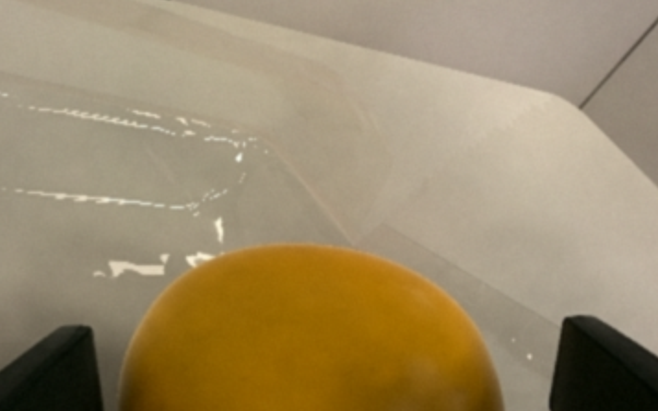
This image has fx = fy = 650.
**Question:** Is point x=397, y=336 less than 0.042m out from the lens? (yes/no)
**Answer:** no

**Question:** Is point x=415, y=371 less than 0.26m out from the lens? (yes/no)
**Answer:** yes

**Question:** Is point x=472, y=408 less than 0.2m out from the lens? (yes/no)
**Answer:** yes

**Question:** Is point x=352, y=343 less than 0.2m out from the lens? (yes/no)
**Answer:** yes

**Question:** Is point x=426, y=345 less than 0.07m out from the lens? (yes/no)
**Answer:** no

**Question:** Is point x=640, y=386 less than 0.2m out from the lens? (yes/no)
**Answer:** yes

